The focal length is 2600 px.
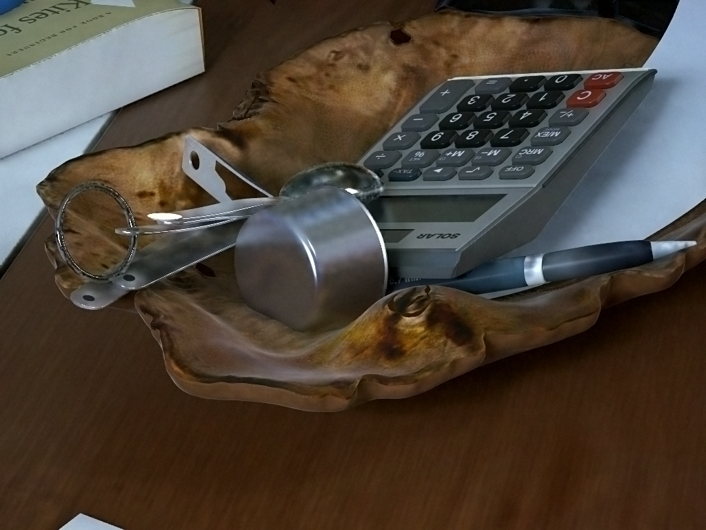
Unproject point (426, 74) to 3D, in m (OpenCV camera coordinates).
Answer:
(0.030, -0.078, 1.066)

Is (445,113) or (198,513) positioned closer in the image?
(198,513)

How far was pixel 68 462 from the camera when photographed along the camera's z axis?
89.1 centimetres

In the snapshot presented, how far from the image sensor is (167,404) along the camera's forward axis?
0.923m

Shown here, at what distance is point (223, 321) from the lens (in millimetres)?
911

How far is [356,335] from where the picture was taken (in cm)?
88.6

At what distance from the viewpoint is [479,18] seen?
108.8 centimetres

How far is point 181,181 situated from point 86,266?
9.3cm

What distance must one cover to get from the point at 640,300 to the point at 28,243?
0.815 feet

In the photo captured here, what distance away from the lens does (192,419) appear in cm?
91.3

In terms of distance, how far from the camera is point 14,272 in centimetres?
102.1

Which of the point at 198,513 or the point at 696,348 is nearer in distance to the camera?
the point at 198,513

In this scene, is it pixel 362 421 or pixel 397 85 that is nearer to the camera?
pixel 362 421

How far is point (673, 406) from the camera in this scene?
0.906 meters

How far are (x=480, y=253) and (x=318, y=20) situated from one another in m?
0.352

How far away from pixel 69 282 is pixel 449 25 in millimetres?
255

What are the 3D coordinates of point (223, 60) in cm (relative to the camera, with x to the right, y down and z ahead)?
(-6.0, -9.5, 120.7)
